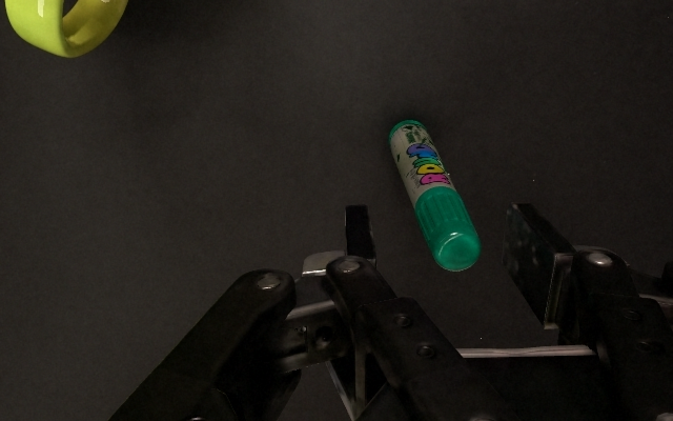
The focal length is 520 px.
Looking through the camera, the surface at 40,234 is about 288 millimetres away.
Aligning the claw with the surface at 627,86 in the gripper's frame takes 113 millimetres right and 29 millimetres up.
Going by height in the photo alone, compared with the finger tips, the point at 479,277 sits lower.
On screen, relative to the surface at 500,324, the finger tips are higher.
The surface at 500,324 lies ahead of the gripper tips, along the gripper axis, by 110 millimetres.
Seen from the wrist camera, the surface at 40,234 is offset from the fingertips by 191 millimetres left.
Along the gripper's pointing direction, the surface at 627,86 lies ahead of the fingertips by 104 millimetres.
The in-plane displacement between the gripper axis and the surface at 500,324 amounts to 70 millimetres right and 113 millimetres down.
